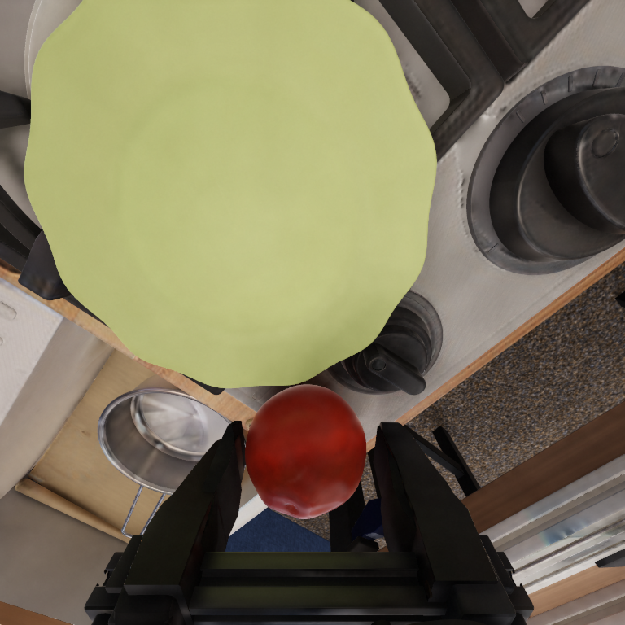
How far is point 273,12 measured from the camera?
0.052m

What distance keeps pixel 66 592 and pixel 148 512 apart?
83mm

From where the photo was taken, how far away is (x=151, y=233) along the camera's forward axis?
69 mm

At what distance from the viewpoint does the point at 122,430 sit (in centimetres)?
18.8

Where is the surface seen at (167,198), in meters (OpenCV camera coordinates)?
(-0.036, -0.028, 0.065)

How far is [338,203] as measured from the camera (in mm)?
66

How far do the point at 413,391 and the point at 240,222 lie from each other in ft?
0.251

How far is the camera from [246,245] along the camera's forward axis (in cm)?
6.9

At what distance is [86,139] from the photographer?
0.200 ft

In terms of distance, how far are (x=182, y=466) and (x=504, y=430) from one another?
3.254 ft

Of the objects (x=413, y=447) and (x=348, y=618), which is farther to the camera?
(x=413, y=447)

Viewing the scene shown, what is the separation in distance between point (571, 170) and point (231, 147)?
8.5 cm

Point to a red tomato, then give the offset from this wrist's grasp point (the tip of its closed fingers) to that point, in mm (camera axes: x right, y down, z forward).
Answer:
[310,460], offset (0, -8, -24)

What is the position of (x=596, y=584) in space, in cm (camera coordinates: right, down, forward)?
(21.9, 21.0, 20.5)

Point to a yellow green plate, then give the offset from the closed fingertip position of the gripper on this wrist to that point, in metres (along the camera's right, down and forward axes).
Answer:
(251, 161), offset (-0.013, -0.087, -0.041)

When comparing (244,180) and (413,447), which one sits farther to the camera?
(413,447)

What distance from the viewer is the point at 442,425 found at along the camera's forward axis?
837mm

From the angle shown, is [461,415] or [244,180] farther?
[461,415]

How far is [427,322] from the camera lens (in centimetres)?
10.3
